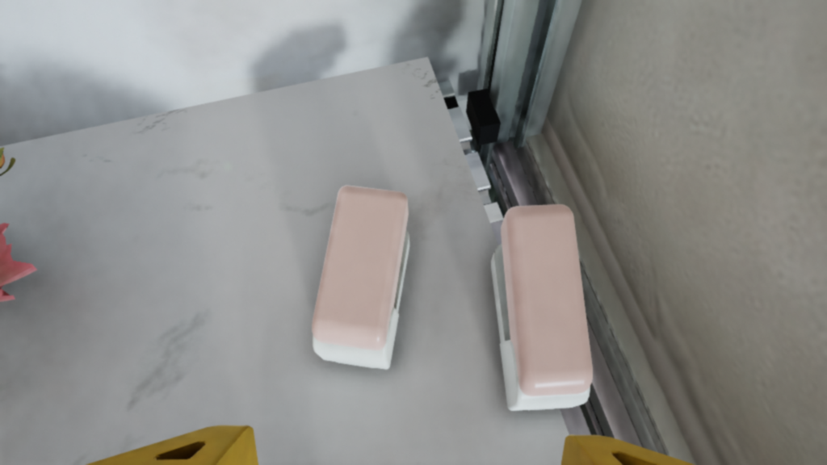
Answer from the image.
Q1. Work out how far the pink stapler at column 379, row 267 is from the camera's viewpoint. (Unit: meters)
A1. About 0.181 meters.

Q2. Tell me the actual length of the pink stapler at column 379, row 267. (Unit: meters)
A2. About 0.062 meters.

